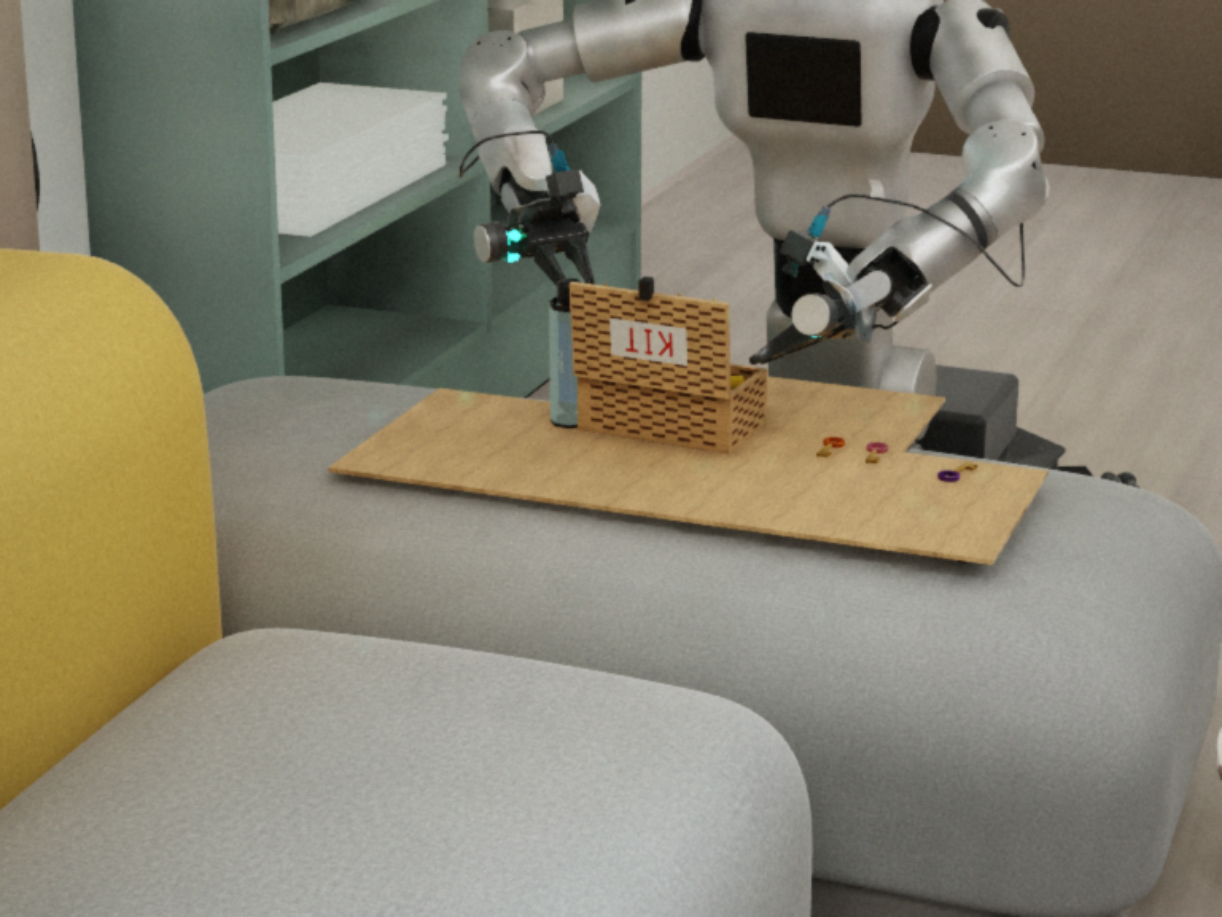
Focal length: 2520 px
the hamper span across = 23 centimetres
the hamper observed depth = 253 centimetres
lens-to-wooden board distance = 256 centimetres
